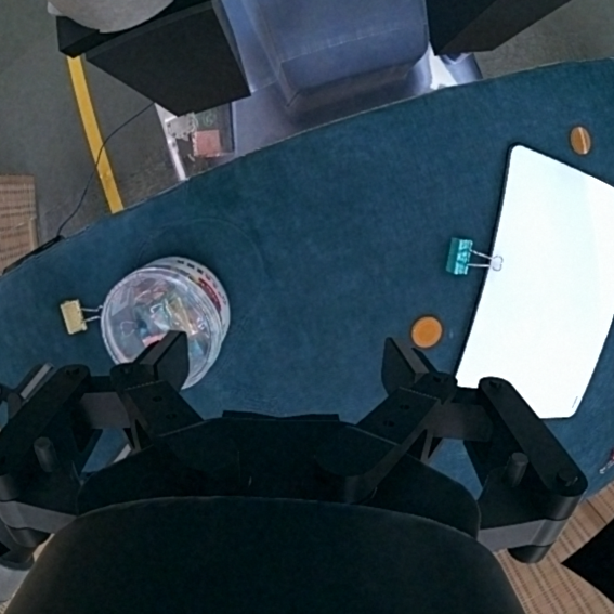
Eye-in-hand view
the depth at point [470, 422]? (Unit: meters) 0.106 m
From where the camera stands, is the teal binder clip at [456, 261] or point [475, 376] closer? the teal binder clip at [456, 261]
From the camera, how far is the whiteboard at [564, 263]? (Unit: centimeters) 32.9 cm
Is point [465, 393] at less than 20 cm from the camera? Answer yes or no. yes
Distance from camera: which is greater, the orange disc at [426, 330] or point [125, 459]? the orange disc at [426, 330]
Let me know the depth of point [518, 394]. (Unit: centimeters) 9.8 cm
